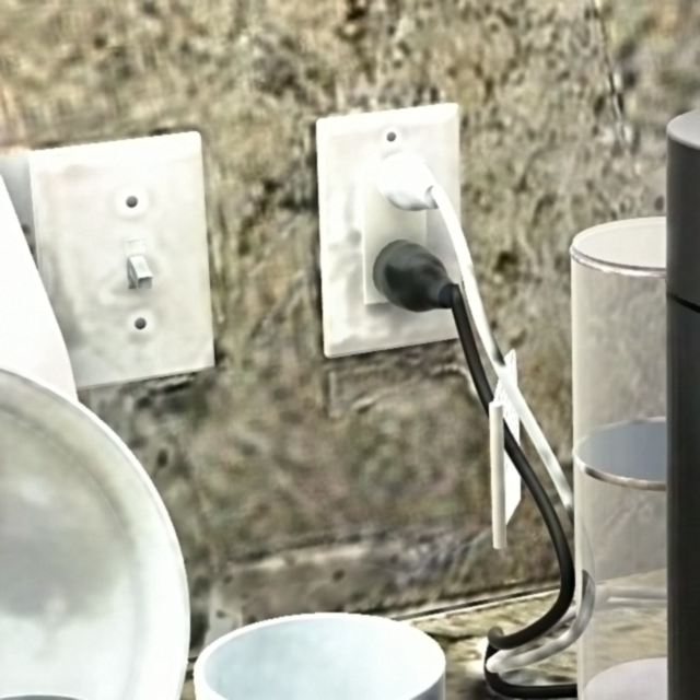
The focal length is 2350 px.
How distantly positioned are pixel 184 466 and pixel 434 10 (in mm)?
248

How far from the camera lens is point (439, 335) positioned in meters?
1.150

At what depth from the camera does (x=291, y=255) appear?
3.662 ft

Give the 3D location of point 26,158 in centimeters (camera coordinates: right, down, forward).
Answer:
(-14.5, -8.6, 105.5)

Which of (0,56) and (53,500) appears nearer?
(53,500)

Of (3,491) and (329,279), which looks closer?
(3,491)

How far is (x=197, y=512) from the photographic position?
1.133 meters

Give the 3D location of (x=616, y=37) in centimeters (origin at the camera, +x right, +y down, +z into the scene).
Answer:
(13.1, -15.3, 115.2)

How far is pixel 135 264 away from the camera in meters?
1.076

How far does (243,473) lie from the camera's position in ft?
3.728

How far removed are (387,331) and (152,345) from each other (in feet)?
0.391

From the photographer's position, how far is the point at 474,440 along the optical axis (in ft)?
3.872

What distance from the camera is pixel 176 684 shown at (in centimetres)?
94.9

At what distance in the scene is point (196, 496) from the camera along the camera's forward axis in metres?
1.130

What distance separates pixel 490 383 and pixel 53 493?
29.0cm

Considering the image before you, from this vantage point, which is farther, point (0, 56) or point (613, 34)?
point (613, 34)

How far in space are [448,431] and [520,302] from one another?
0.074 meters
